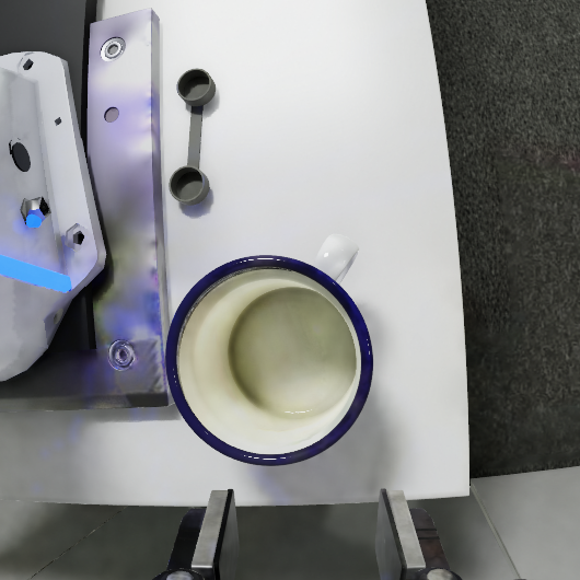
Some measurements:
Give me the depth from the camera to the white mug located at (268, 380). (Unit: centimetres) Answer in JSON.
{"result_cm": 32.2}
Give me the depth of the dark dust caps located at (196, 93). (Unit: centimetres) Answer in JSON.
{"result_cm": 33.8}
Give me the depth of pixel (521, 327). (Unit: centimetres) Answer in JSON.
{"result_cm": 100.7}
